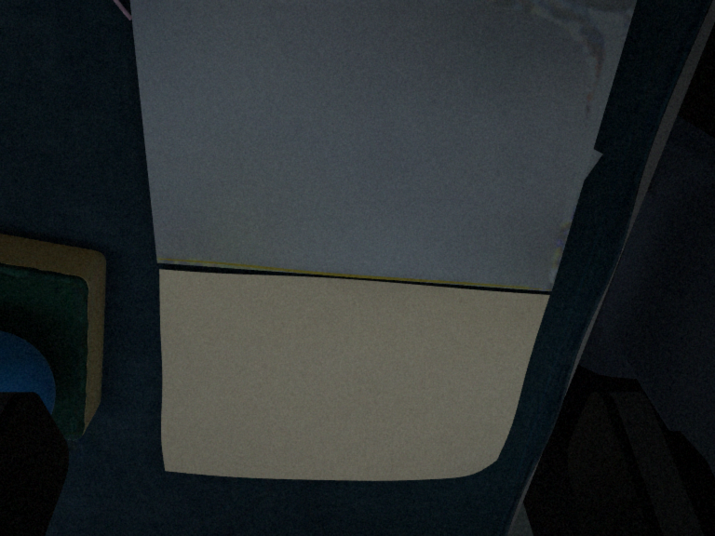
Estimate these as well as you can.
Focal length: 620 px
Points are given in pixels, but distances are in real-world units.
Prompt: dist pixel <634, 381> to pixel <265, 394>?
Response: 597 mm

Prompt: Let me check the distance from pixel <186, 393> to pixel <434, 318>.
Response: 151 mm

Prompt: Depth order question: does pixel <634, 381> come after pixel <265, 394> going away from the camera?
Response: yes

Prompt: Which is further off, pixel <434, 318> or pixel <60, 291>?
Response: pixel <434, 318>

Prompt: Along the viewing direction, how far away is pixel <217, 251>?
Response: 318 mm

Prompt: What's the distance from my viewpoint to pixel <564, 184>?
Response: 304 mm

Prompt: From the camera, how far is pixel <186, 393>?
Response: 364 mm

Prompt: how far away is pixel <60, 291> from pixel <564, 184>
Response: 249 mm

